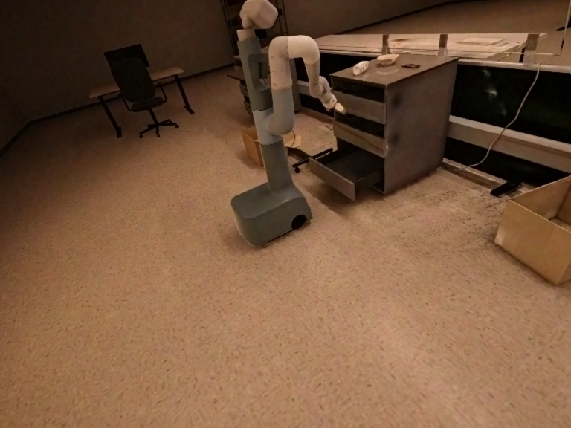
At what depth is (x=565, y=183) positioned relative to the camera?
164.2cm

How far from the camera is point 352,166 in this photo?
2.419 meters

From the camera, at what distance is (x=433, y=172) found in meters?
2.443

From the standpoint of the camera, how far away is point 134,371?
1.511 metres

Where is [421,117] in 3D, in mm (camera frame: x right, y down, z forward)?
(943, -669, 2026)

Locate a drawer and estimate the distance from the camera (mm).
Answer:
(344, 169), 2403 mm

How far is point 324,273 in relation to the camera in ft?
5.903

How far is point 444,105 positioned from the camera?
81.82 inches

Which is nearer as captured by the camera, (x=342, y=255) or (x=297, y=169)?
(x=342, y=255)

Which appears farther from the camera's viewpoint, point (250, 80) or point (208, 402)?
point (250, 80)

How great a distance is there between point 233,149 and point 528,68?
2.829 m

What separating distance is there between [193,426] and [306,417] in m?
0.493

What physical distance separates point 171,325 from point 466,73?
102.78 inches

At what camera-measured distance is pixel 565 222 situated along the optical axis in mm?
1755

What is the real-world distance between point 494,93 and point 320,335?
1.975 meters

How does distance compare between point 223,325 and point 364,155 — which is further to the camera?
point 364,155

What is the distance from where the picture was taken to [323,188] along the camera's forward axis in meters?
2.554

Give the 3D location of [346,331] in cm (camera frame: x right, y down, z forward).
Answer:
(30.6, 59.5, 147.2)
